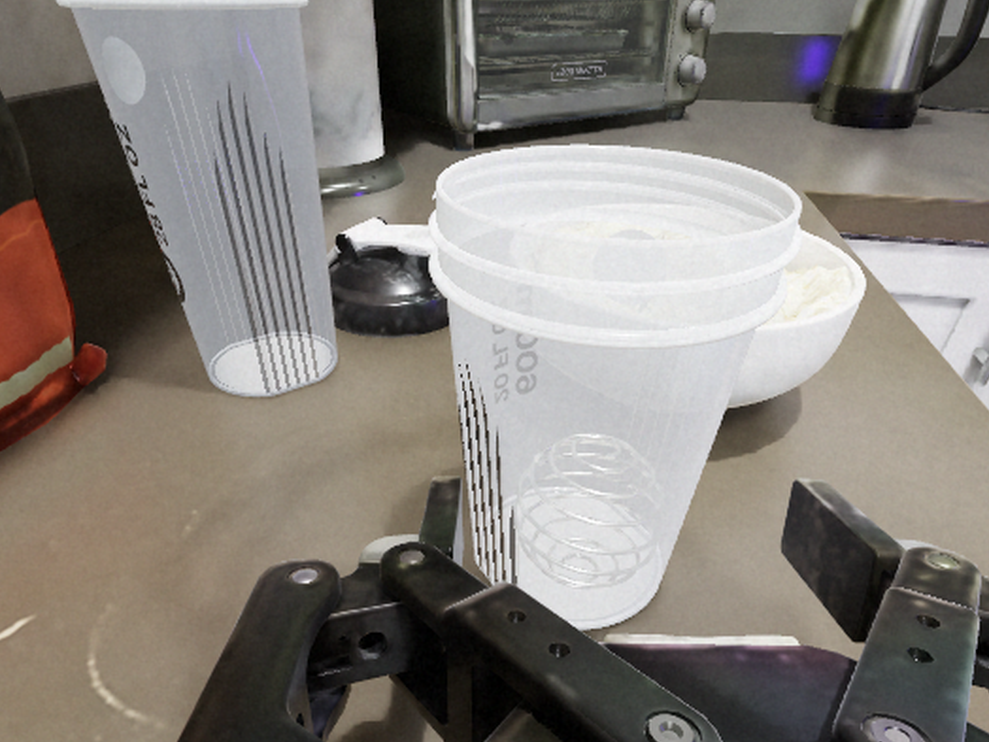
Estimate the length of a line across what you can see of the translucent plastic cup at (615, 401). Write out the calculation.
Real span ~ 15.0 cm
Edges: (615, 145), (615, 623)
Span in pixels = 623 - 145 = 478 px
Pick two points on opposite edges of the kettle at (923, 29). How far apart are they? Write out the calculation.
Real span ~ 17.0 cm
Edges: (855, 5), (974, 47)
Span in pixels = sqrt((974 - 855)**2 + (47 - 5)**2) = 126 px
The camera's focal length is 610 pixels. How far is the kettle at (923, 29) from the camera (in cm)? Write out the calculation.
Distance = focal length * real span / span in pixels = 610 * 17.0 / 126 = 82.3 cm
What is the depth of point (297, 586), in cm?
10.4
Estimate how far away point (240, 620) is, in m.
0.096
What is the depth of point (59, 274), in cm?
29.3
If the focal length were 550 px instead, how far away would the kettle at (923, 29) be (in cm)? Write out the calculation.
Distance = focal length * real span / span in pixels = 550 * 17.0 / 126 = 74.2 cm
